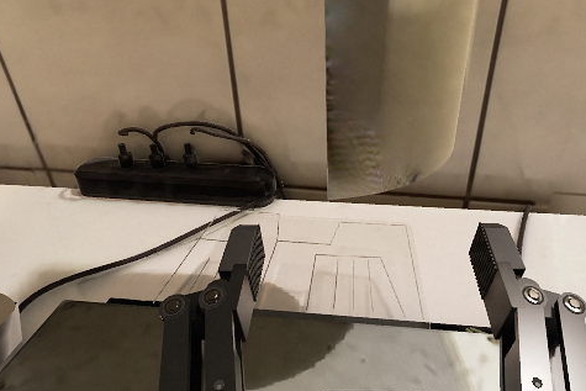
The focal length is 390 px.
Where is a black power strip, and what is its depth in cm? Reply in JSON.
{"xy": [196, 178], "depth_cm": 51.8}
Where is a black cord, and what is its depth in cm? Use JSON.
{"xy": [137, 258], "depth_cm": 43.2}
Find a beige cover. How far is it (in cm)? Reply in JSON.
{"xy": [374, 8], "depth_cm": 12.4}
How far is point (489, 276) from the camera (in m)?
0.118
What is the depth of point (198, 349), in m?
0.109
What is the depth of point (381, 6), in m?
0.124
